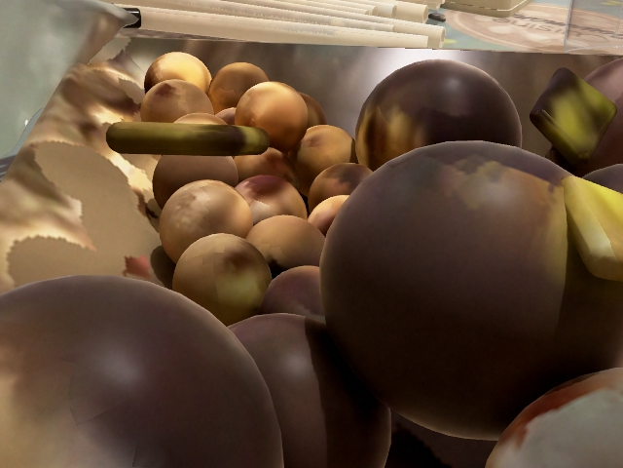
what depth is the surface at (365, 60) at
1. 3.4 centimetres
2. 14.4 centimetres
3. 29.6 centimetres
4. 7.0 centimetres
3
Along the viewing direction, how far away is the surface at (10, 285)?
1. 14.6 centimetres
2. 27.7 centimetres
1
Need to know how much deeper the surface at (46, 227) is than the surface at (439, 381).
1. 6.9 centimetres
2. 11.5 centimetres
1
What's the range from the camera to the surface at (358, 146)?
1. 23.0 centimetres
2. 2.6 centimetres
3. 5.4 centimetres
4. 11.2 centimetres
1
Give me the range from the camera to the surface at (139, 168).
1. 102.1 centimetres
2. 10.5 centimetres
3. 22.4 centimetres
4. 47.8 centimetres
3
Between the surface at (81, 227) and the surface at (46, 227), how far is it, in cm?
1.1 centimetres
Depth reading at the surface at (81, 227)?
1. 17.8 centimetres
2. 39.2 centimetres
1
